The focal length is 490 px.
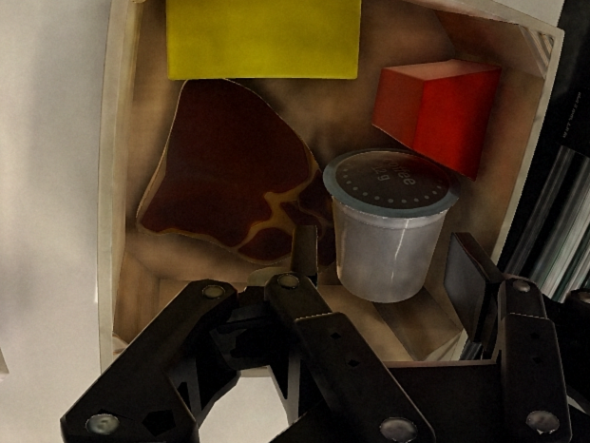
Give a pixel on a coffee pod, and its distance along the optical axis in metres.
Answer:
[377,233], 0.166 metres

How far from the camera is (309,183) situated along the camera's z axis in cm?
18.8

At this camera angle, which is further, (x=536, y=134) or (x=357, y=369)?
(x=536, y=134)

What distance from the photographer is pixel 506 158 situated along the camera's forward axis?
6.13 inches

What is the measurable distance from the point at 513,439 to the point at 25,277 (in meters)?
0.195

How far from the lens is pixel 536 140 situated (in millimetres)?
146

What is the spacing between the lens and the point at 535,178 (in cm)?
27.8

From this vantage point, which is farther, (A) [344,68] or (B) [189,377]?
(A) [344,68]

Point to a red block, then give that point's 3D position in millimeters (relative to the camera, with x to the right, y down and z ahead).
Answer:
(431, 115), at (45, -35, 156)

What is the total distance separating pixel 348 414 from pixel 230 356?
4.9 cm

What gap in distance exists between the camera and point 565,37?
243 mm

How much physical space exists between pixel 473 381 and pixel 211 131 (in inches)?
4.80

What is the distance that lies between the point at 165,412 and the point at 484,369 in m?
0.064

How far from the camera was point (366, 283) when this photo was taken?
18.3cm

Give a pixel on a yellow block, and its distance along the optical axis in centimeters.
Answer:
(220, 12), 13.7 centimeters

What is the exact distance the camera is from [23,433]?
0.223 m

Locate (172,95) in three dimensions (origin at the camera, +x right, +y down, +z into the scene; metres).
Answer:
(-0.044, -0.046, 0.171)

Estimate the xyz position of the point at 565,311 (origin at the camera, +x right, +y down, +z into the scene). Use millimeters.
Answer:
(73, 23, 117)

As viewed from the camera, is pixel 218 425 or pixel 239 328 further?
pixel 218 425

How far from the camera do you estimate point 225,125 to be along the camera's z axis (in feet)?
0.562
